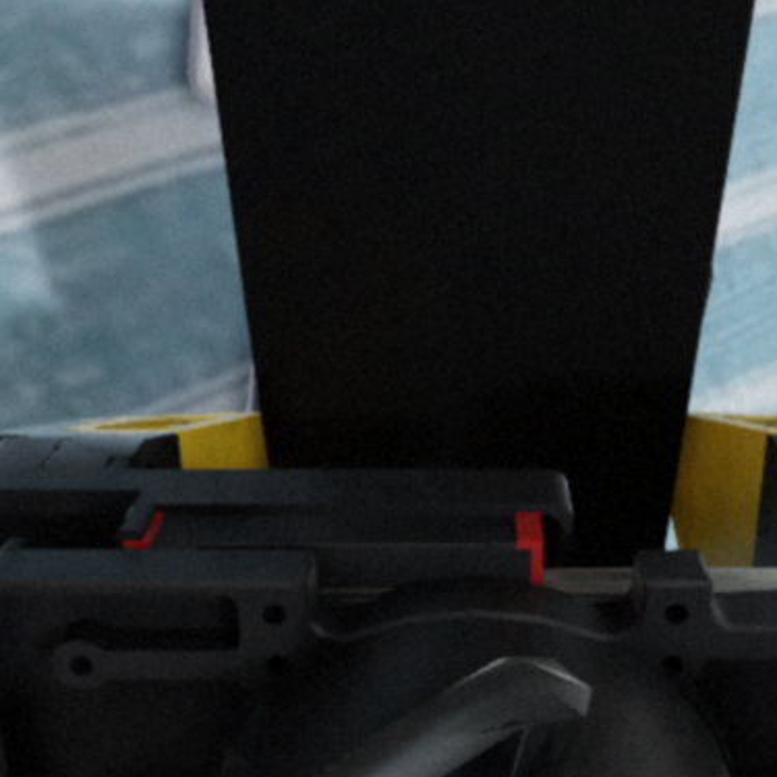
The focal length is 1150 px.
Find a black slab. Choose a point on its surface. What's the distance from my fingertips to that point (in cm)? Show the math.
Where the fingertips would meet: at (469, 445), depth ≈ 21.7 cm
Black slab: at (432, 164), depth ≈ 16.8 cm
Forward = object depth − fingertip depth = 16.8 − 21.7 = -4.9 cm
Right of the fingertips ≈ -0.6 cm
Down from the fingertips ≈ -4.4 cm
Straight-line distance = √(forward² + right² + down²) = √((-4.9)² + (-0.6)² + (-4.4)²) = 6.6 cm
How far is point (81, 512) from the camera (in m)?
0.13
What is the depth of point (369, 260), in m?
0.18
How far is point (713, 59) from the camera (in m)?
0.16
